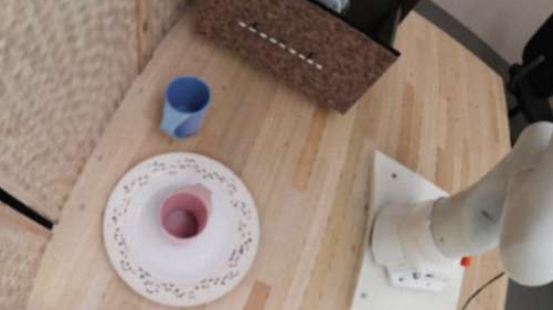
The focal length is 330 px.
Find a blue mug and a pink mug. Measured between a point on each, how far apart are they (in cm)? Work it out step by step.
Blue mug: pixel (192, 100), depth ≈ 63.5 cm
Pink mug: pixel (180, 220), depth ≈ 57.2 cm
Gap across the image ≈ 22.1 cm
Depth gap = 63.5 - 57.2 = 6.3 cm
Straight-line distance = sqrt(gap across the image^2 + depth gap^2) = sqrt(22.1^2 + 6.3^2) = 23.0 cm
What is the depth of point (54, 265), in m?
0.511
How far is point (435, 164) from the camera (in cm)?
75.1
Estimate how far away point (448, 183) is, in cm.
74.1
